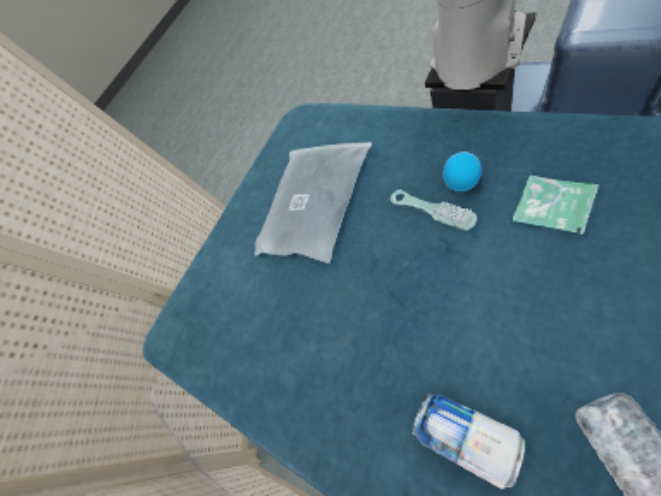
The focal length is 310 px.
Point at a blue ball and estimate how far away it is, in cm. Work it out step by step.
Location: (458, 179)
Edge pixels: (449, 158), (475, 184)
Size in the image = √((475 - 449)² + (184 - 158)²) = 37 px
Real size ≈ 6.0 cm
Depth = focal length · real size / size in the image = 310 · 6.0 / 37 = 50.3 cm
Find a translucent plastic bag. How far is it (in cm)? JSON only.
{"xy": [303, 181], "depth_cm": 66.3}
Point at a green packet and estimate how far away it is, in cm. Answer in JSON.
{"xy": [563, 210], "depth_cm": 47.0}
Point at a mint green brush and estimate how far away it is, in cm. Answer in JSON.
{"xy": [443, 214], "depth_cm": 52.5}
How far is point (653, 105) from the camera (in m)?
0.630
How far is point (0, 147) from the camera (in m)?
0.712
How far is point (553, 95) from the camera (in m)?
0.679
